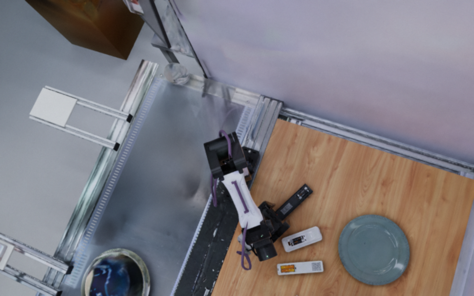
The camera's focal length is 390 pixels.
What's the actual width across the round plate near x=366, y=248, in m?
The real width of the round plate near x=366, y=248 is roughly 0.22 meters.
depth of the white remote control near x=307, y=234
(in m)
From the lens, the white remote control near x=307, y=234 is about 1.30 meters away.
